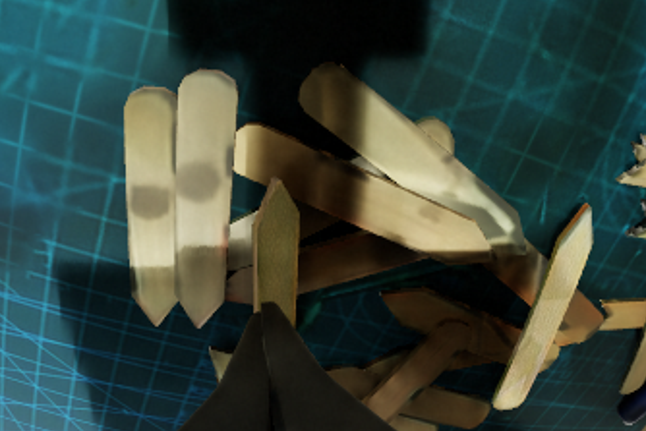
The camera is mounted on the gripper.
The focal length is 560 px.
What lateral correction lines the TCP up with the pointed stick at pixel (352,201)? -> Laterally, the pointed stick at pixel (352,201) lies away from the gripper tips by 1.7 cm to the right.
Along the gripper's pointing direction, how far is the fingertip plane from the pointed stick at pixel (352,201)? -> The fingertips would draw level with the pointed stick at pixel (352,201) after a forward move of 0.8 cm.
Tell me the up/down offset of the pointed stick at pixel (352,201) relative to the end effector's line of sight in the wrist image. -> To line the gripper up with the pointed stick at pixel (352,201) in its own frame, it must move 2.6 cm up.
